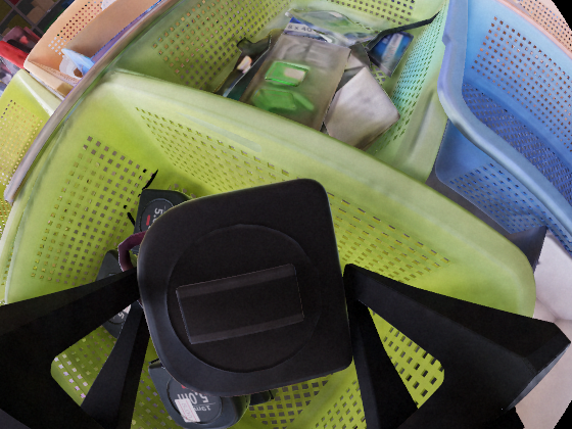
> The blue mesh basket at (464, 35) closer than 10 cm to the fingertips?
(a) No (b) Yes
(a)
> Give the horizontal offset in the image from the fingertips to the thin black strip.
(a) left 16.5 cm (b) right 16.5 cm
(b)
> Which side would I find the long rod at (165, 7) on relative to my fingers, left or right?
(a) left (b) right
(a)
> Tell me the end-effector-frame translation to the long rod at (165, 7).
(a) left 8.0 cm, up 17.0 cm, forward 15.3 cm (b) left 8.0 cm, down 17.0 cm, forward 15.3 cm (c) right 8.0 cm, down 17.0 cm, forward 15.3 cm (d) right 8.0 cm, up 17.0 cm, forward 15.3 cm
(a)
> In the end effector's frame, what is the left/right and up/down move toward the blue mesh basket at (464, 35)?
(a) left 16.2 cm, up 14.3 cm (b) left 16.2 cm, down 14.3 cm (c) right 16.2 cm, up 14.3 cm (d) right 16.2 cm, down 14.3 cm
(c)
